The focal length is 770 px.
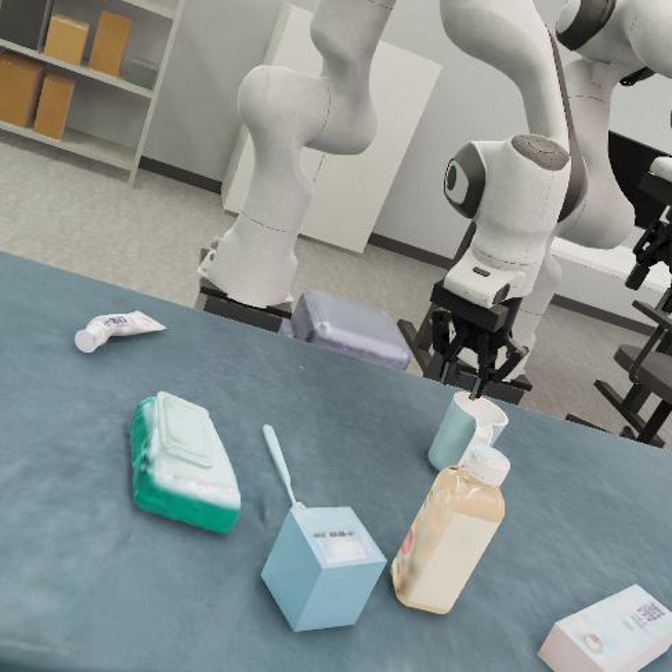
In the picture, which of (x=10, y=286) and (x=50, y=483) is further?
(x=10, y=286)

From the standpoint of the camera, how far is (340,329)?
1440mm

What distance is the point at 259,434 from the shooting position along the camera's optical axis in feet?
3.222

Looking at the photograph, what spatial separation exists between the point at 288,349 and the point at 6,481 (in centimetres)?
60.4

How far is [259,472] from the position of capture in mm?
906

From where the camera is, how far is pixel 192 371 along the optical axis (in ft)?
3.492

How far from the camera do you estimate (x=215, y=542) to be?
0.762m

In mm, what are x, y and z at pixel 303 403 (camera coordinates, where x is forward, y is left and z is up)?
(1110, 48, -97)

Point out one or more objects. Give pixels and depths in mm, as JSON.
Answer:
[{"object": "drink bottle", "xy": [468, 510], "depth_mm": 745}, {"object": "white toothpaste tube", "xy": [137, 321], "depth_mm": 1089}, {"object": "small blue box", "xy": [321, 559], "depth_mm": 671}]

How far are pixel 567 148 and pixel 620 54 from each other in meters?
0.538

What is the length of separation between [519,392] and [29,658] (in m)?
1.128

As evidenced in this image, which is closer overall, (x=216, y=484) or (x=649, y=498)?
(x=216, y=484)

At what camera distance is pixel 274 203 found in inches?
51.01

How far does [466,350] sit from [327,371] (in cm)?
37.3

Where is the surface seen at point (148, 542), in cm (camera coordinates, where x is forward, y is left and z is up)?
(72.3, 18.0, -19.8)

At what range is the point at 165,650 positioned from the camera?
61.8cm

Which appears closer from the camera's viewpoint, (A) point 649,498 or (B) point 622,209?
(A) point 649,498

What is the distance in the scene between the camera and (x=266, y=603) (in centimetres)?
71.5
